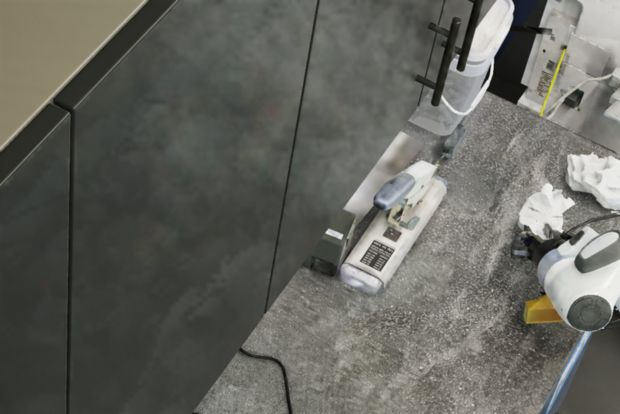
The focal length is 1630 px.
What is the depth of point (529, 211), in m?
2.971
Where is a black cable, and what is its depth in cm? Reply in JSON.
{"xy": [288, 401], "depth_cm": 271.0}
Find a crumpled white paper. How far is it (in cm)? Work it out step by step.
Location: (539, 211)
Endpoints: (525, 202), (563, 220)
Apparent size = √((563 − 525)² + (220 − 202)²) = 42 px
Actual size ≈ 7.7 cm
Depth = focal length × actual size ÷ apparent size = 1630 × 7.7 ÷ 42 = 298.8 cm
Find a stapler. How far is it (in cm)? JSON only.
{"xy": [361, 272], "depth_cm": 288.4}
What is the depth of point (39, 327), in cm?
132.0
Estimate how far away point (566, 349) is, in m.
2.873
